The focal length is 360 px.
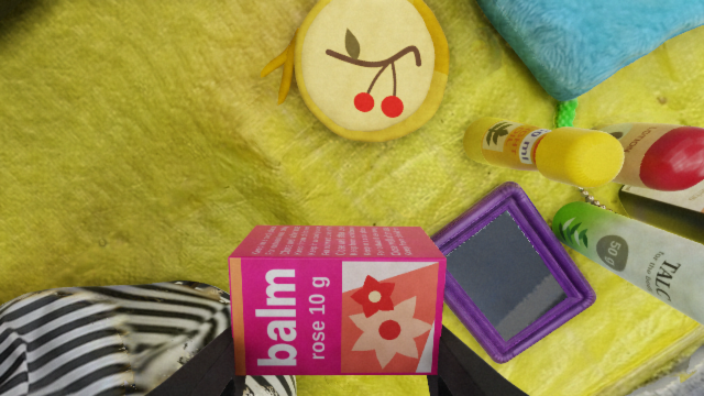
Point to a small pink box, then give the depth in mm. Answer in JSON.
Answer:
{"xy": [345, 309], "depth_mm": 89}

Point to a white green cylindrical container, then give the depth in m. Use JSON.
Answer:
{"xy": [594, 231], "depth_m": 0.216}

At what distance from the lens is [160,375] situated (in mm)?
158

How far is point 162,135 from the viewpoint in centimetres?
23.2

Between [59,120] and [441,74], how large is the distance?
0.817 ft

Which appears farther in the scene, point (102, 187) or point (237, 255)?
point (102, 187)

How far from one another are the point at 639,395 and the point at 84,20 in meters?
0.48

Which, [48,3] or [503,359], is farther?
[503,359]

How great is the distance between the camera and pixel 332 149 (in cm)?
24.0

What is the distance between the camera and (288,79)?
0.23m

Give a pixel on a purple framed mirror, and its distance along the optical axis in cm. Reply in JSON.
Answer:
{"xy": [537, 295], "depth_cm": 26.3}

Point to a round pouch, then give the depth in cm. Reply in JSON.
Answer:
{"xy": [373, 88], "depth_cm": 21.6}

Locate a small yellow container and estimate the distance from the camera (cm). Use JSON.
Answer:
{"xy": [485, 132], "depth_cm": 21.0}

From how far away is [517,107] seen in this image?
23.9 cm

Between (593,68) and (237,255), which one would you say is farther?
(593,68)

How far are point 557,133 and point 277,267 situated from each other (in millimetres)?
129

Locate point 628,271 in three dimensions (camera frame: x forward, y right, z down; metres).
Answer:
(0.189, 0.147, 0.039)

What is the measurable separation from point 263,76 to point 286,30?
32mm

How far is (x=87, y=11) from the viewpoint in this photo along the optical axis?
0.22 m

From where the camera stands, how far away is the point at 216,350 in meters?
0.08

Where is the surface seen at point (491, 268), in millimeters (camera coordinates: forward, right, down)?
(256, 100, 51)

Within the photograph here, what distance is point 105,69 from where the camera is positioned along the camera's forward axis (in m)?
0.23
